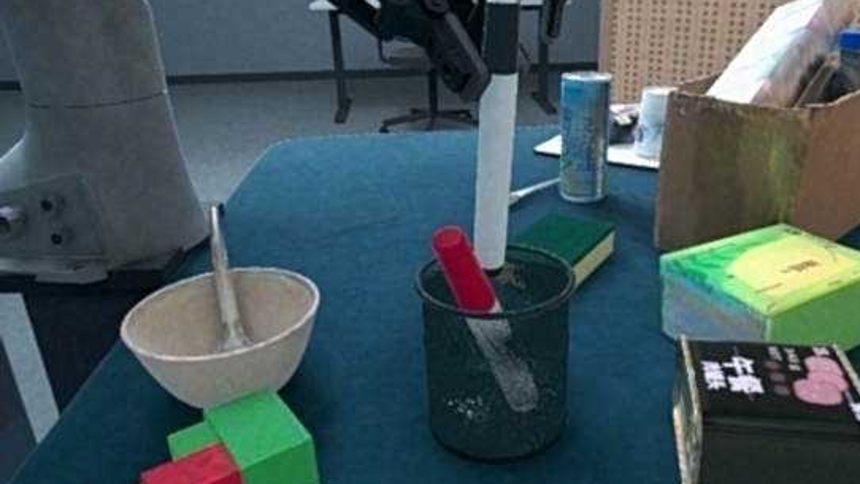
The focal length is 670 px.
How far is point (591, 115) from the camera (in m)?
0.724
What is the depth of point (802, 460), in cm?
31.7
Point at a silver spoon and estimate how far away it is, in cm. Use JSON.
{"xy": [218, 246], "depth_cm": 47.8}
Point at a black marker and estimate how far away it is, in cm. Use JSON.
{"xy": [492, 165], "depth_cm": 33.1}
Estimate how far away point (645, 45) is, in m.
1.624
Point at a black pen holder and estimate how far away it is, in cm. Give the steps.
Position in the image: (464, 430)
Edges: (425, 362), (568, 348)
Apparent size = √((568 − 425)² + (362 − 348)²) = 144 px
Physical size ≈ 8.0 cm
Distance = focal length × physical size ÷ apparent size = 670 × 8.0 ÷ 144 = 37.2 cm
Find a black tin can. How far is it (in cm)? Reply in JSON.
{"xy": [737, 432], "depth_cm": 32.1}
